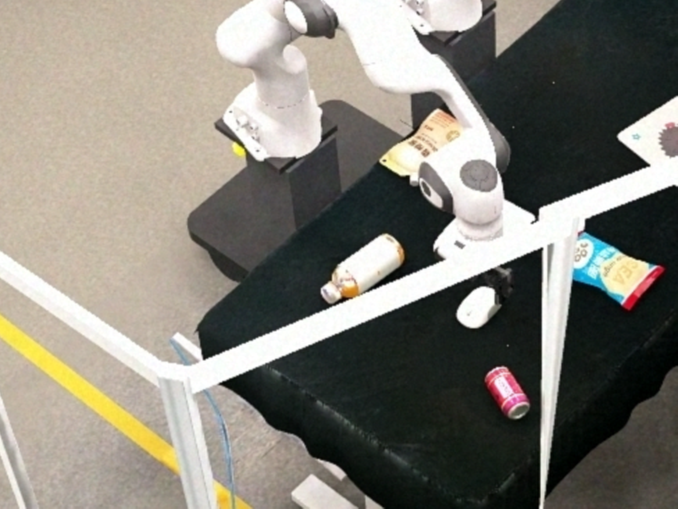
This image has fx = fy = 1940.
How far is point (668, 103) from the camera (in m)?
4.077
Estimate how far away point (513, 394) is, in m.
3.586
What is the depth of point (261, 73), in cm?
390.2
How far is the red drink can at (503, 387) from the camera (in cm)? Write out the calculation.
True size: about 10.1 cm
Opposite edges: (492, 370), (522, 415)
Apparent size = sqrt((522 - 492)^2 + (415 - 370)^2) = 54 px
Depth = focal length * true size / apparent size = 1940 * 10.1 / 54 = 362.9 cm
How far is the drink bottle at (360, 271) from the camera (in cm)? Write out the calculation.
True size: about 15.5 cm
Opposite edges: (337, 288), (399, 243)
Apparent size = sqrt((399 - 337)^2 + (288 - 243)^2) = 77 px
Depth = focal length * true size / apparent size = 1940 * 15.5 / 77 = 390.5 cm
